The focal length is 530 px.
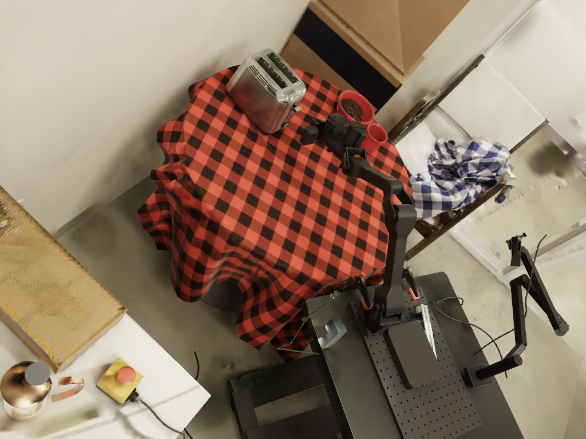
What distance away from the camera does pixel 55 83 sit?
4.171 feet

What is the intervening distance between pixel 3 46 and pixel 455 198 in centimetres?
184.7

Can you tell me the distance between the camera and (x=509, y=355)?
5.043 feet

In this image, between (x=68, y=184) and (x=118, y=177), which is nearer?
(x=68, y=184)

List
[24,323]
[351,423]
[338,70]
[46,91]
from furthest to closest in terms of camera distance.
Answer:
[338,70]
[351,423]
[46,91]
[24,323]

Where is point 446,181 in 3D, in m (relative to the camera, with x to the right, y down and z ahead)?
(0.688, -0.171, 2.382)

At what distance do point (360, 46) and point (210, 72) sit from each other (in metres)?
0.735

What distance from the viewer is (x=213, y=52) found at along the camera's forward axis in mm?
1935

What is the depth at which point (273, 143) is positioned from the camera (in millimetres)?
1854

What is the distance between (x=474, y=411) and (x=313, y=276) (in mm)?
638

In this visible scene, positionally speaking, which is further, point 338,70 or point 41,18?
point 338,70

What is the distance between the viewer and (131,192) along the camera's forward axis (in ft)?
7.763

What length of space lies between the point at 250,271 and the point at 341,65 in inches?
48.01

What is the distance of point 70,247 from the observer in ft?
6.953

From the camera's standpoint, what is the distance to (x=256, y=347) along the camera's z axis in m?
1.864

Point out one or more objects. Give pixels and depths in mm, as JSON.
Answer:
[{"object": "emergency stop button", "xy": [122, 383], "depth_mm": 1155}, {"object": "coffee press lid", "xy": [27, 380], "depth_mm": 979}, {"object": "silver toaster", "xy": [269, 112], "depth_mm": 1769}, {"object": "red bowl", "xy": [366, 108], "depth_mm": 2119}, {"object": "chair", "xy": [518, 121], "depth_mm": 2525}, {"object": "cylindrical container", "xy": [32, 412], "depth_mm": 1074}]

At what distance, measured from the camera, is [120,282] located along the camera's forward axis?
7.030ft

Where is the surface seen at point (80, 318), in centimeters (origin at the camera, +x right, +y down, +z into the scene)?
(-48.0, 22.5, 120.0)
